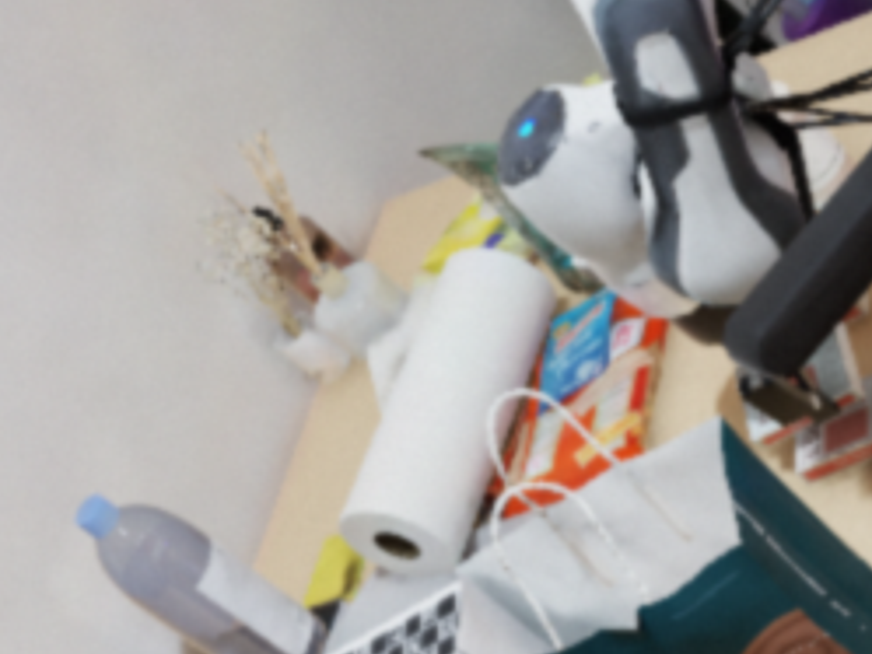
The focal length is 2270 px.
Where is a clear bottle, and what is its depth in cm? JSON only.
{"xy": [197, 585], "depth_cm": 185.6}
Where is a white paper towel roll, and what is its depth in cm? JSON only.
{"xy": [488, 351], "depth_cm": 194.9}
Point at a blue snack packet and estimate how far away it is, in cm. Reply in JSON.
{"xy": [565, 372], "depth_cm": 193.9}
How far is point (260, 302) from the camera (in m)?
2.164
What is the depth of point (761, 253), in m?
1.374
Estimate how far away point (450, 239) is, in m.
2.173
